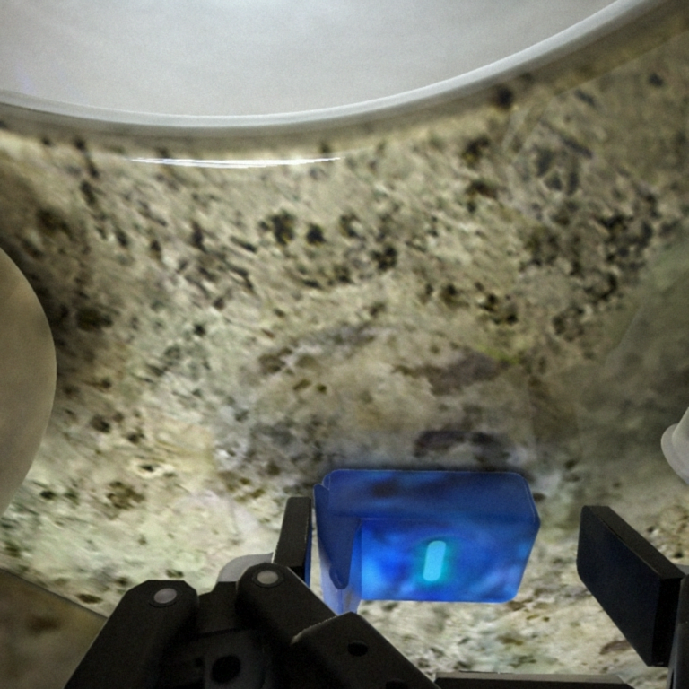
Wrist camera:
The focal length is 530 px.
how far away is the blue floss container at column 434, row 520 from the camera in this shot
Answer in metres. approximately 0.142 metres
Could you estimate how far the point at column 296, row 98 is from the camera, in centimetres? approximately 16.2 centimetres
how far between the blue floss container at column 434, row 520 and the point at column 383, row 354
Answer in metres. approximately 0.048 metres
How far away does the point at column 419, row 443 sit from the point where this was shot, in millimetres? approximately 150 millimetres
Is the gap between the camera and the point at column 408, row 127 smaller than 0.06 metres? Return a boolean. false
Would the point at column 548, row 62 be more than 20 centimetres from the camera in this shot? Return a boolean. false
